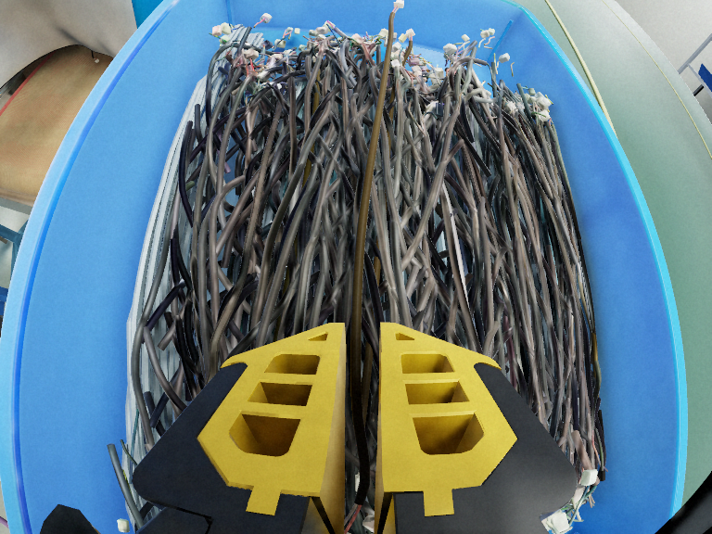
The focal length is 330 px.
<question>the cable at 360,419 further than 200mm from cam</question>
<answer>no</answer>
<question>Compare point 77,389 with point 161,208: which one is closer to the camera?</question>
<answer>Going with point 77,389.</answer>
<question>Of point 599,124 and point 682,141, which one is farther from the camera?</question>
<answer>Looks like point 682,141.</answer>
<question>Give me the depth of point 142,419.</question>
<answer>Around 93mm.</answer>
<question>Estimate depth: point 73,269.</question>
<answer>I'd estimate 90mm.</answer>
